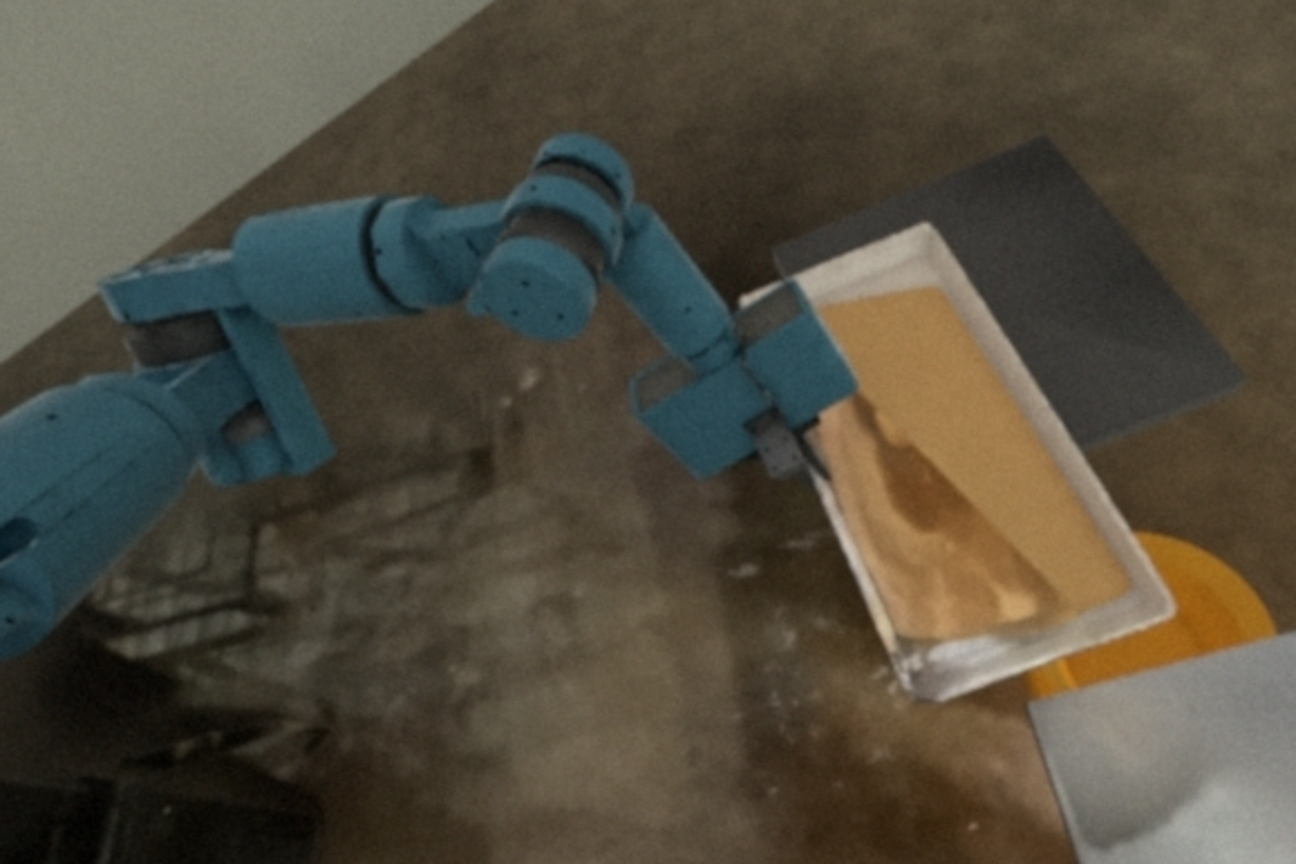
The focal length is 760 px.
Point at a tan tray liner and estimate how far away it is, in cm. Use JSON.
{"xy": [961, 518], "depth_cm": 60.4}
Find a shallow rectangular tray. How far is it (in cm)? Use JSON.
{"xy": [921, 679], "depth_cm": 56.2}
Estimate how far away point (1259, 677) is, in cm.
54.3
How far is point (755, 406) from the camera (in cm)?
54.2
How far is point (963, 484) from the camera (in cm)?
61.6
